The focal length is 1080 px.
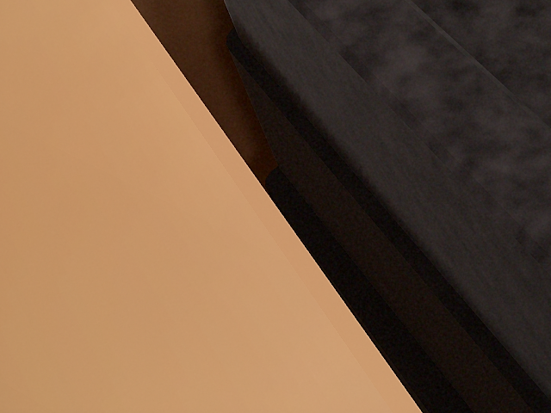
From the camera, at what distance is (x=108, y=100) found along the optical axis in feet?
0.67

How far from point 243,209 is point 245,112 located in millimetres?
278

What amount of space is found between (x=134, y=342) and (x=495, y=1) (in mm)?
171

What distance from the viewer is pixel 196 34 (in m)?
0.41

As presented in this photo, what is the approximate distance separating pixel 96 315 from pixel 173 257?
1.6 cm

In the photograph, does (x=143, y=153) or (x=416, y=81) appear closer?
(x=143, y=153)

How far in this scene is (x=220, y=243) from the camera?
17.8 cm

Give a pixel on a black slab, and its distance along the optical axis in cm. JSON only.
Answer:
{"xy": [451, 334], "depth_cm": 30.6}

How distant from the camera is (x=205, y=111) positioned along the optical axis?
19.6cm

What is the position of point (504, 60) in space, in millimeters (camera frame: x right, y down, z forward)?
(61, -39, 284)

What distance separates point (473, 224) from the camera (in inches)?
9.51

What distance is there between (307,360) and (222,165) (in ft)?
0.14

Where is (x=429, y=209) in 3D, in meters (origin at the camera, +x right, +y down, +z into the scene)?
(0.038, 0.001, 0.269)

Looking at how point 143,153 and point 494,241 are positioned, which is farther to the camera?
point 494,241

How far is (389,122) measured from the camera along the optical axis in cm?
25.6

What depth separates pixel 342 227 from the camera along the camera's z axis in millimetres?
370

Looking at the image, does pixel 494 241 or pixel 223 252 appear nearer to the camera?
pixel 223 252

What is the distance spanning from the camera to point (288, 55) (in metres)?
0.32
